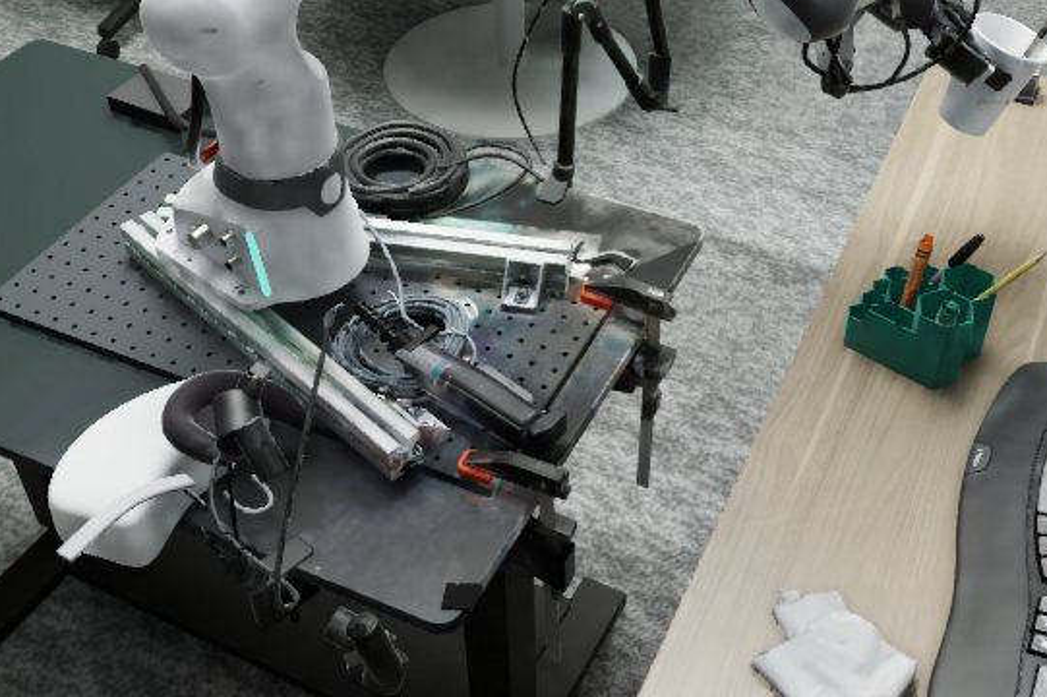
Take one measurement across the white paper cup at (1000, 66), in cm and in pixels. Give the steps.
True size: about 12.7 cm
Opposite edges: (973, 135), (1019, 23)
Size in pixels = sqrt((1019 - 973)^2 + (135 - 23)^2) = 121 px
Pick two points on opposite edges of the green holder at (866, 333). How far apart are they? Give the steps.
True size: about 11.7 cm
Opposite edges: (893, 371), (944, 269)
Size in pixels = sqrt((944 - 893)^2 + (371 - 269)^2) = 114 px
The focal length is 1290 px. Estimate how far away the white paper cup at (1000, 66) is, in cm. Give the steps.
Depth = focal length * true size / size in pixels = 1290 * 12.7 / 121 = 135.4 cm
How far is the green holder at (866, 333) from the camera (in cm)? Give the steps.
Depth = focal length * true size / size in pixels = 1290 * 11.7 / 114 = 132.4 cm
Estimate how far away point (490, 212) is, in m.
1.519
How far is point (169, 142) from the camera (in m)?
1.615
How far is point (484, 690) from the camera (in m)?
1.692
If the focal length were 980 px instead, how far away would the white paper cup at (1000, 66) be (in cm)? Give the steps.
Depth = focal length * true size / size in pixels = 980 * 12.7 / 121 = 102.9 cm
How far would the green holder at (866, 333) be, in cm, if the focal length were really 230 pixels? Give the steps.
Depth = focal length * true size / size in pixels = 230 * 11.7 / 114 = 23.6 cm
